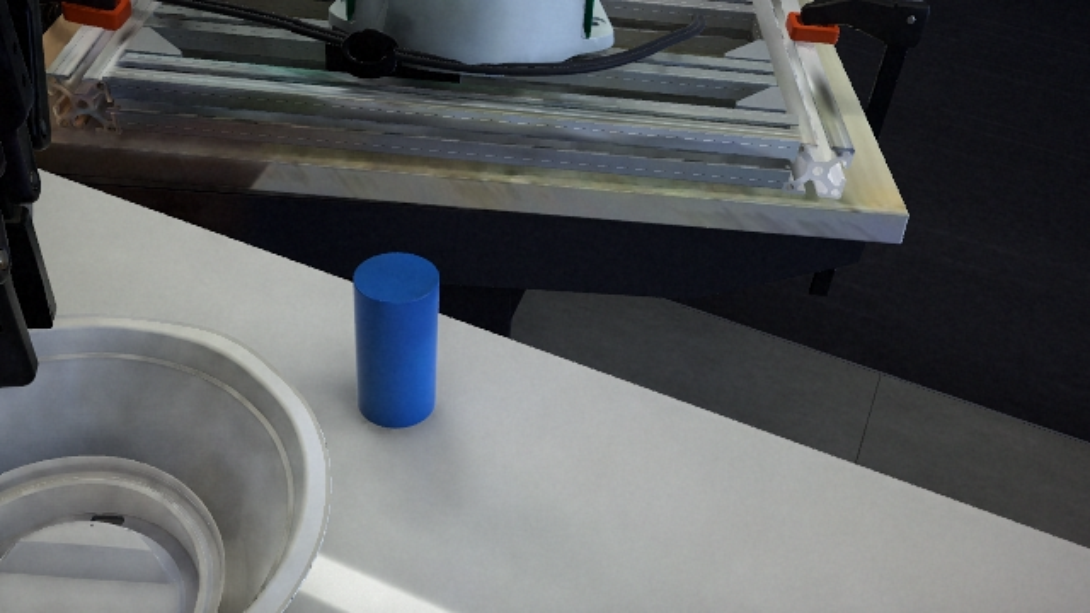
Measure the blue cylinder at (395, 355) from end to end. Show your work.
Actual span ≈ 6.6 cm
Edge pixels: (395, 252), (395, 428)
Span in pixels = 428 - 252 = 176 px
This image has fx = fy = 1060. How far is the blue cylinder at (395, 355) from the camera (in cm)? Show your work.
Distance from the camera = focal length · actual span / span in pixels = 1060 · 6.6 / 176 = 39.8 cm
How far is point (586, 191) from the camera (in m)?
0.68
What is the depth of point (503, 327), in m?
0.77
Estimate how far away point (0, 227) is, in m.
0.25
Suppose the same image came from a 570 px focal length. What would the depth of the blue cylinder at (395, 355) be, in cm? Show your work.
Distance from the camera = focal length · actual span / span in pixels = 570 · 6.6 / 176 = 21.4 cm
